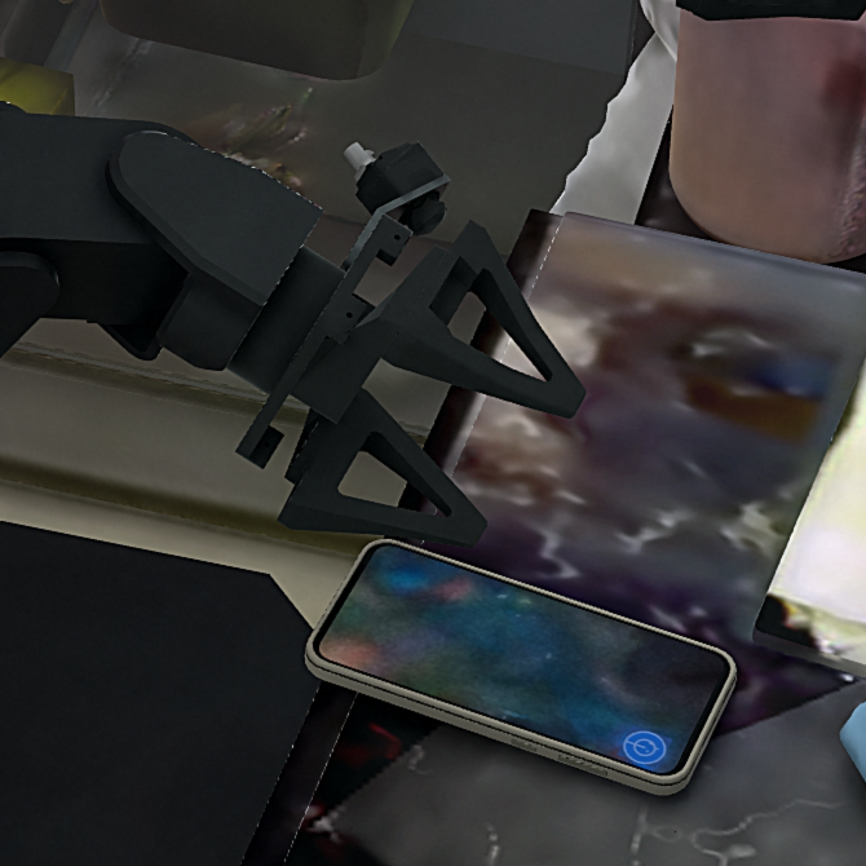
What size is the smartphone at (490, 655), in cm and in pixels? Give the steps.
True size ≈ 16.5 cm
Opposite edges: (330, 602), (713, 730)
Size in the image = √((713 - 330)² + (730 - 602)²) = 404 px
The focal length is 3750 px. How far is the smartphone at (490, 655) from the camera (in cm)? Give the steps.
Distance from the camera = focal length × true size / size in the image = 3750 × 16.5 / 404 = 153.2 cm
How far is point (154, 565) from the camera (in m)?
2.382
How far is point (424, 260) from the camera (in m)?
1.402
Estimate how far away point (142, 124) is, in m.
1.441
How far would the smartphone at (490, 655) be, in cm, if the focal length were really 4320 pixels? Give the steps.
Distance from the camera = focal length × true size / size in the image = 4320 × 16.5 / 404 = 176.4 cm
